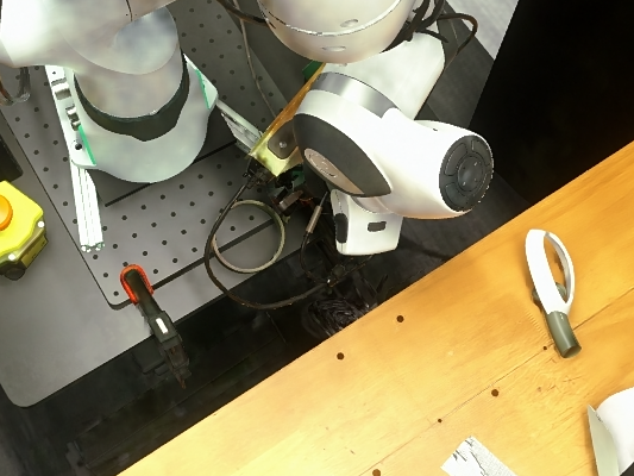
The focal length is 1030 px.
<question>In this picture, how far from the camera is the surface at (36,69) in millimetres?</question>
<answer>1260 millimeters</answer>
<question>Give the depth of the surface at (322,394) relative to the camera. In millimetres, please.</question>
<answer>1136 millimeters</answer>
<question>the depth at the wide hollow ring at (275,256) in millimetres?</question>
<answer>1177 millimeters</answer>
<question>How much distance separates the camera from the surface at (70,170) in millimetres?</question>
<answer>1190 millimeters</answer>
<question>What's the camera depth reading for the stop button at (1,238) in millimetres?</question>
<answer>1134 millimeters</answer>
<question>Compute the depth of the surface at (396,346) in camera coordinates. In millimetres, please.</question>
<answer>1157 millimeters</answer>
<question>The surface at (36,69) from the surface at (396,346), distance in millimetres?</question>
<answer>552 millimeters</answer>
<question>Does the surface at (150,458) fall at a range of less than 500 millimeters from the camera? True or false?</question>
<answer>False</answer>
